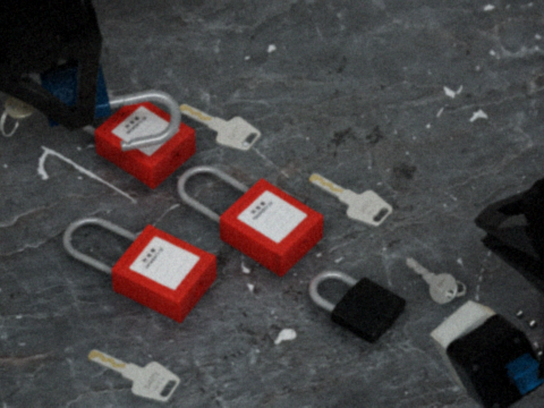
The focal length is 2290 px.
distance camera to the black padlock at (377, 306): 4.1 ft
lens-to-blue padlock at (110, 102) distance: 4.1 ft
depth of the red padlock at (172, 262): 4.1 ft
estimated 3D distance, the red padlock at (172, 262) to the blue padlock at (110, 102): 0.3 ft
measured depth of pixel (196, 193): 4.3 ft
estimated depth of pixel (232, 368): 4.1 ft
